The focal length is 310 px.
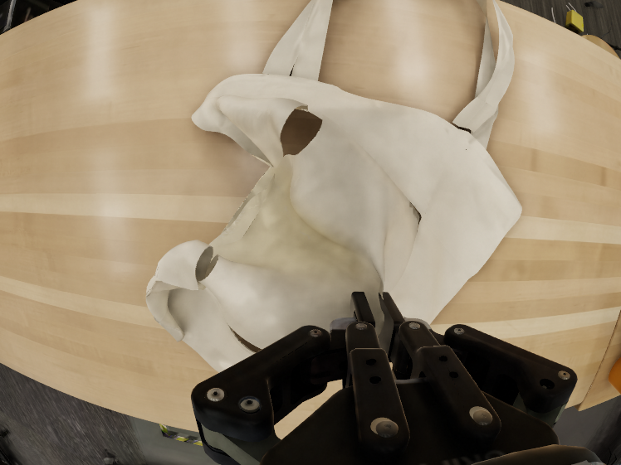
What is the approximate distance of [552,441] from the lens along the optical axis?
5.3cm

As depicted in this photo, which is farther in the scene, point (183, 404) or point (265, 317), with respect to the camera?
point (183, 404)

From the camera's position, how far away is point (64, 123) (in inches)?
11.18

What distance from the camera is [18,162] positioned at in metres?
0.29

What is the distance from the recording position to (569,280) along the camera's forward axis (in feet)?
1.05

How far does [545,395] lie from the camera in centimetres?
6.9

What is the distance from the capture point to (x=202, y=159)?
0.968 feet

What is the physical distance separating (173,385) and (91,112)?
355 millimetres

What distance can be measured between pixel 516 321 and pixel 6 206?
726 mm

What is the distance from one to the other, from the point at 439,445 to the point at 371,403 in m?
0.02

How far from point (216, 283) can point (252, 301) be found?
0.079 ft

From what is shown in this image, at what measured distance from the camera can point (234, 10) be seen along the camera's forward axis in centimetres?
26.3

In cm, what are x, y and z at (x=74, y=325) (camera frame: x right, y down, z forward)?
(-32.9, 13.0, 33.7)

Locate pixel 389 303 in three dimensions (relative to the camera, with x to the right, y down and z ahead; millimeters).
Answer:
(38, 34, 145)

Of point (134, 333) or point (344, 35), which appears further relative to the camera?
point (134, 333)

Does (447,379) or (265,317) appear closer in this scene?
(447,379)

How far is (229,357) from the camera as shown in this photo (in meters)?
0.27
